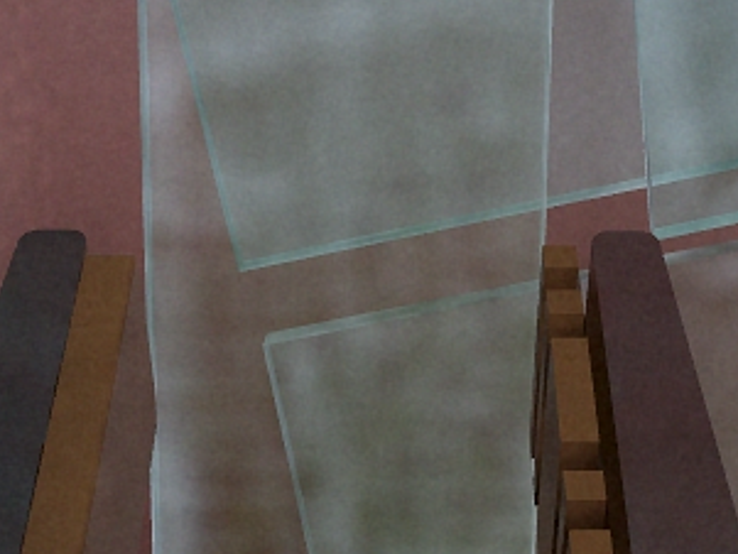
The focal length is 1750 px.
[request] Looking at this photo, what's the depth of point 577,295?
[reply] 10cm
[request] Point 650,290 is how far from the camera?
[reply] 10cm
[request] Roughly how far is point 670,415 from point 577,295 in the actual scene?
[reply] 1cm
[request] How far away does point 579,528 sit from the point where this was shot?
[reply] 9cm
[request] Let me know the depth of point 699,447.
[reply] 9cm
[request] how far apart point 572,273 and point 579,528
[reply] 2cm
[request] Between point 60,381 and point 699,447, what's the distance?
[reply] 3cm
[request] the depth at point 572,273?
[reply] 10cm
